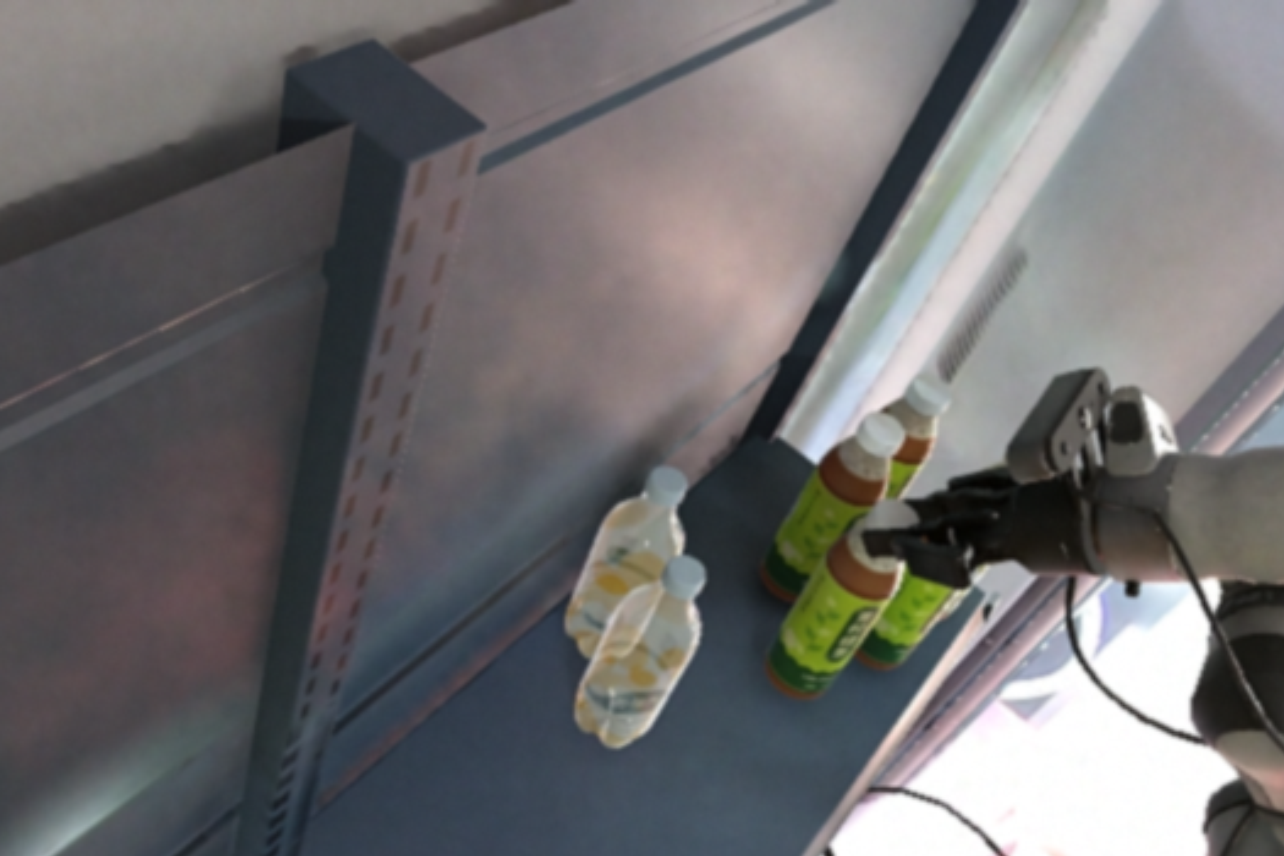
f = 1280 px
Not the length, the width: how wide is the tea bottle near (830, 622), in inches?
Answer:
~2.4 in
To pick up the lemon soda bottle near (632, 688), how wide is it across, in inches?
Answer:
~2.6 in
How far is the lemon soda bottle near (632, 688) from where the picture was taken, in inches?
Answer:
~38.0 in
